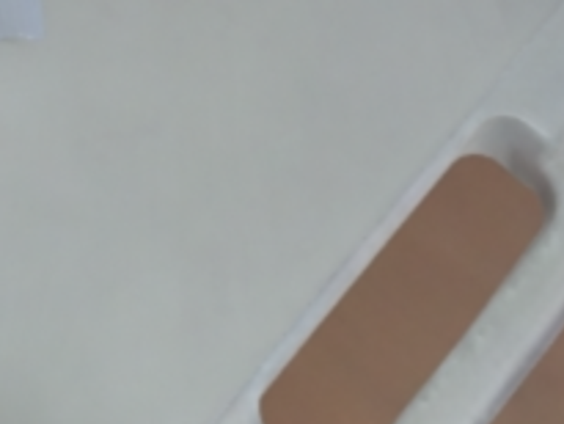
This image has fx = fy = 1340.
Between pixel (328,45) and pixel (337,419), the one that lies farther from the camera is pixel (337,419).
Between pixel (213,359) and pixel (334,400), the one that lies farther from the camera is pixel (334,400).
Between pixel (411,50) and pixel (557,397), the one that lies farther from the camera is pixel (557,397).
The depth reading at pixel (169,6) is 32 cm.
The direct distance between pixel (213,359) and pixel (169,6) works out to 9 cm.
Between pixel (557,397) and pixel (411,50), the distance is 25 cm.
